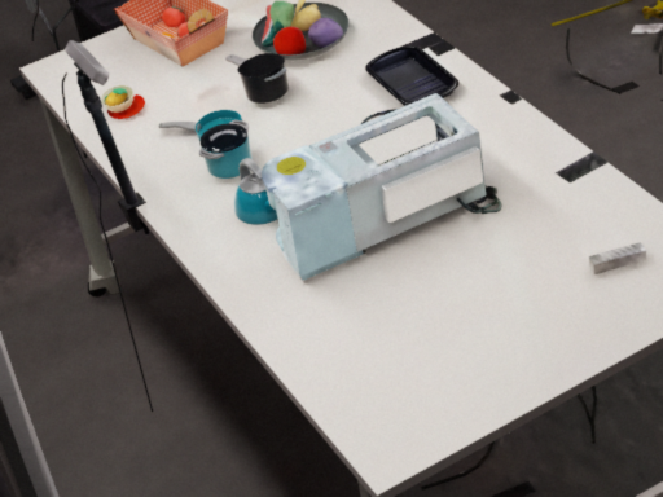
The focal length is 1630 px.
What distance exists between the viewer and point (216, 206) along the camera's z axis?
144.88 inches

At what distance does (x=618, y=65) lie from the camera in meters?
5.210

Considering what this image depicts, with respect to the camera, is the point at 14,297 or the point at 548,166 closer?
the point at 548,166

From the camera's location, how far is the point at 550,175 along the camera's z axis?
359.0 cm

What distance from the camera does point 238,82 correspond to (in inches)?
159.90

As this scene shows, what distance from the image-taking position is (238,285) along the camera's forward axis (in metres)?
3.455

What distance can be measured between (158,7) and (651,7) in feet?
6.265

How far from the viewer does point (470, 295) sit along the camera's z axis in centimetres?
332.3

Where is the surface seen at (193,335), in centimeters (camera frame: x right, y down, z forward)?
(-38.2, 24.2, 451.1)

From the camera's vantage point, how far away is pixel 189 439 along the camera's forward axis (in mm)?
4201

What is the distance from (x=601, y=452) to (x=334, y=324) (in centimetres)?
96.9

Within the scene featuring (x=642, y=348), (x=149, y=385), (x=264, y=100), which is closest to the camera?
(x=642, y=348)

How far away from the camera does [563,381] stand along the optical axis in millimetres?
3098

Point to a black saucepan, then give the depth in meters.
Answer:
[260,89], 3.922 meters

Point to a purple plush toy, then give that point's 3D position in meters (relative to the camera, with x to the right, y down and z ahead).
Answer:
(325,38), at (-0.015, -0.526, 4.076)

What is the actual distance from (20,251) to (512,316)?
2124 mm

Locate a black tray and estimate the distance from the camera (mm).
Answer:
(402, 65), 4008 mm

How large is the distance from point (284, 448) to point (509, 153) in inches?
39.24

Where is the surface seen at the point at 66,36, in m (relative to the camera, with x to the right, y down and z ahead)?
(-0.955, -0.763, 5.880)

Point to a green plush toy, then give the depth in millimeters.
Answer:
(281, 16), 4091 millimeters
